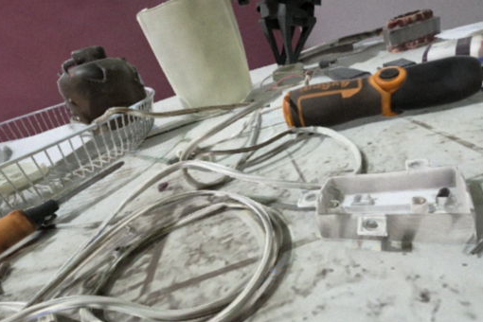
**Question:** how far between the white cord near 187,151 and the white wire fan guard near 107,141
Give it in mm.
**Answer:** about 347 millimetres

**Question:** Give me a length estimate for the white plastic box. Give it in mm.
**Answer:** about 87 millimetres

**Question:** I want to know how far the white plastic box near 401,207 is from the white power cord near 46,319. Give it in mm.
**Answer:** about 181 millimetres

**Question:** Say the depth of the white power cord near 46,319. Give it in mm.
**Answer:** about 140 millimetres

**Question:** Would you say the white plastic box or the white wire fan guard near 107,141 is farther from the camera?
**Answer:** the white wire fan guard

